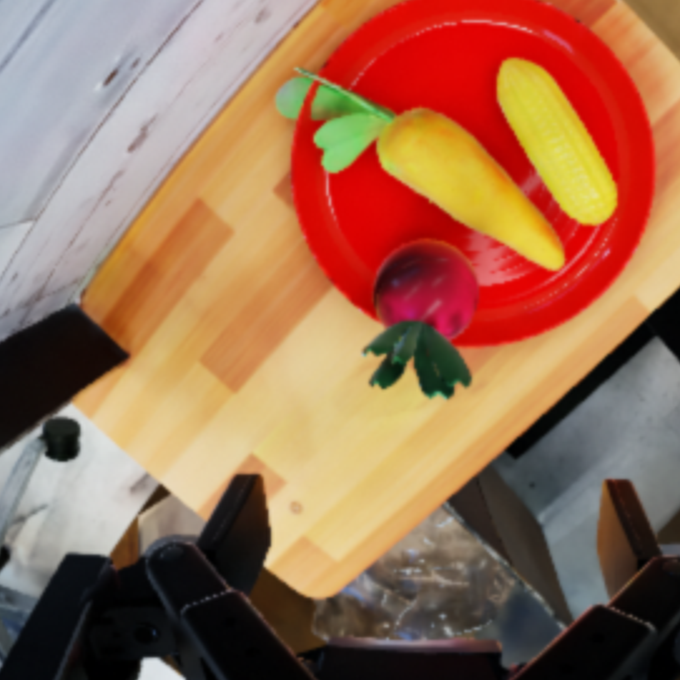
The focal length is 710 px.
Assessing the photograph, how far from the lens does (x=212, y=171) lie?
0.376 meters

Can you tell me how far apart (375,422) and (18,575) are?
3.954ft

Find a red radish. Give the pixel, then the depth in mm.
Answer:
(420, 307), 323 mm

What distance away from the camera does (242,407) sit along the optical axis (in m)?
0.418

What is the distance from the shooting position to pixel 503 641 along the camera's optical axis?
114.5cm

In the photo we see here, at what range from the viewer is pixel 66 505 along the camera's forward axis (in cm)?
120.7

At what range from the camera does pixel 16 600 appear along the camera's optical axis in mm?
1125

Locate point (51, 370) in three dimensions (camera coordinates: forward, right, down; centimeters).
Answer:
(35.7, -15.4, 1.6)

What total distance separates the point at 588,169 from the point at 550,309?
0.267 feet

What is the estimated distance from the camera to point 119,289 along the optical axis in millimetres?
407

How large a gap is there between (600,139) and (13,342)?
322 mm

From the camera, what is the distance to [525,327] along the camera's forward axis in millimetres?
360

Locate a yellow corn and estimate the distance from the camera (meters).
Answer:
(590,191), 0.312 meters

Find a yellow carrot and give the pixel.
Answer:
[445,164]

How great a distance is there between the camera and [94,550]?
123.2cm

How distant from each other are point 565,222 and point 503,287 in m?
0.048

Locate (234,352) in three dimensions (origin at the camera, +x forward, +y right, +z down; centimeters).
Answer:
(40.7, -6.1, 0.7)
